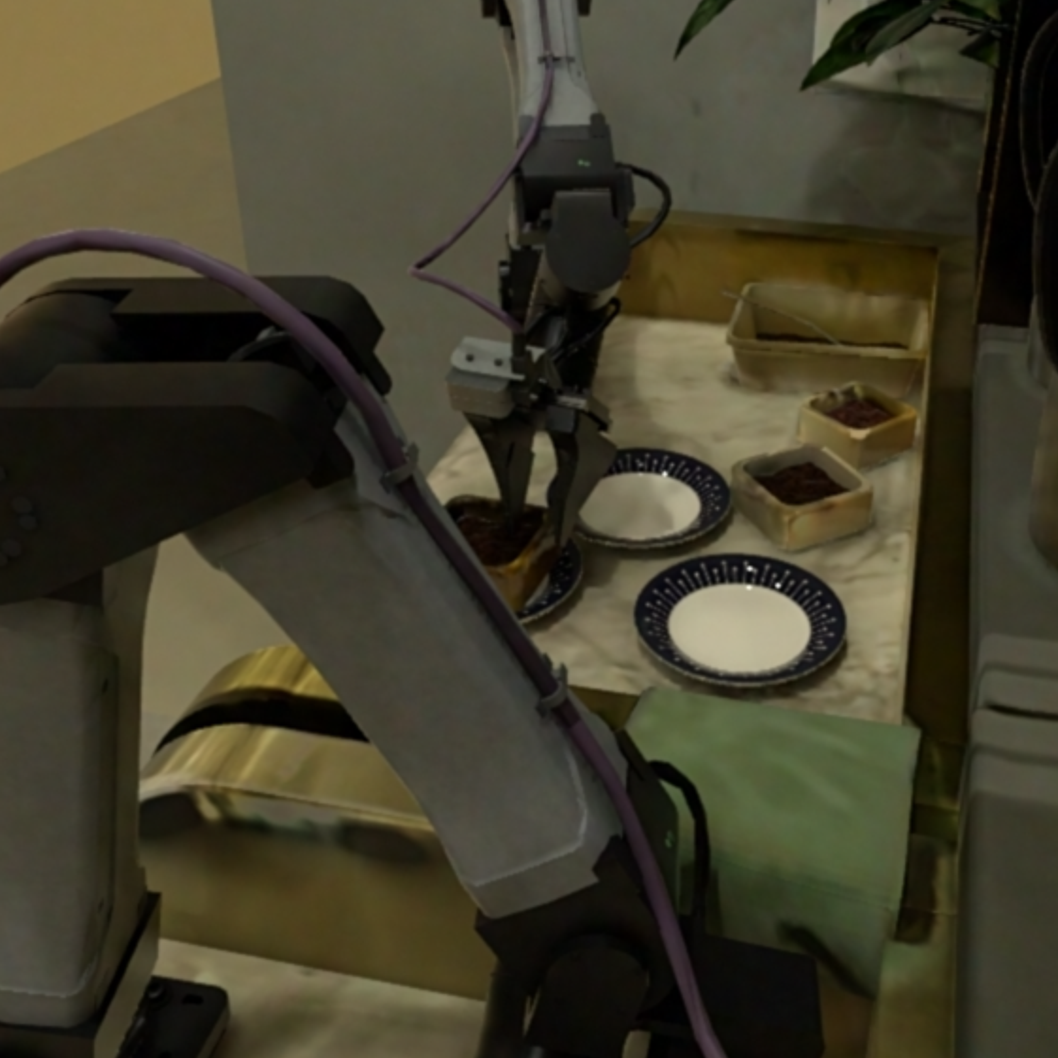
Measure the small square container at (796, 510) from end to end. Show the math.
Actual span ≈ 10.6 cm
Endpoints: (739, 511), (865, 479)
Span in pixels = √((865 − 739)² + (511 − 479)²) = 130 px
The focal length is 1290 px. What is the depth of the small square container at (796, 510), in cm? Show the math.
Depth = focal length × actual span ÷ span in pixels = 1290 × 10.6 ÷ 130 = 105.2 cm
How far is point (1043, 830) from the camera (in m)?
0.537
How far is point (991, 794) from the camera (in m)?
0.554
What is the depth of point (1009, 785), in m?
0.559
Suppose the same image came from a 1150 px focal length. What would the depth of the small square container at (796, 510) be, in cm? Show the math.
Depth = focal length × actual span ÷ span in pixels = 1150 × 10.6 ÷ 130 = 93.8 cm
